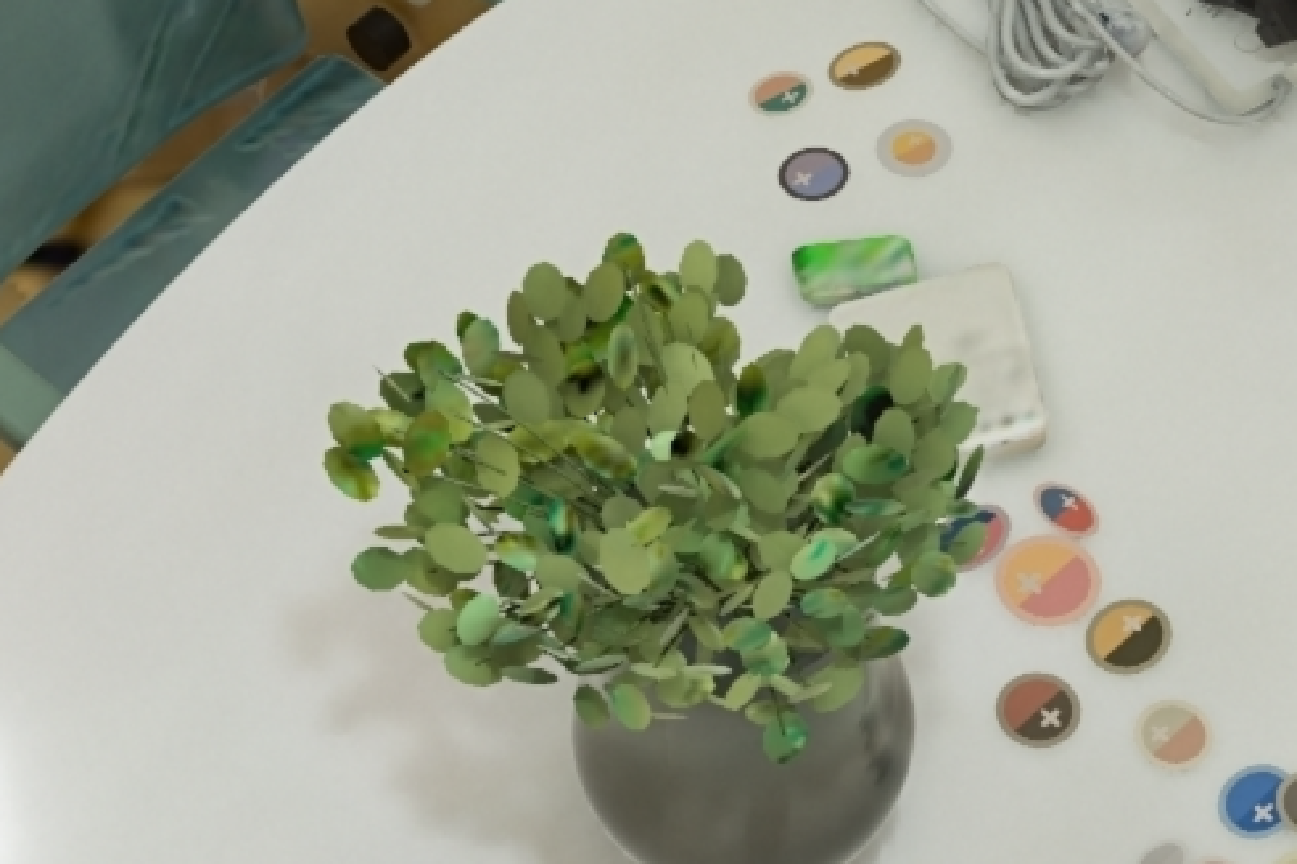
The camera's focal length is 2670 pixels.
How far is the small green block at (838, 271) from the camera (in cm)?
184.0
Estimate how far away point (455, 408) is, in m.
1.374
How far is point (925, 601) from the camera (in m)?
1.725
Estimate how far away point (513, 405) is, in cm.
139.0
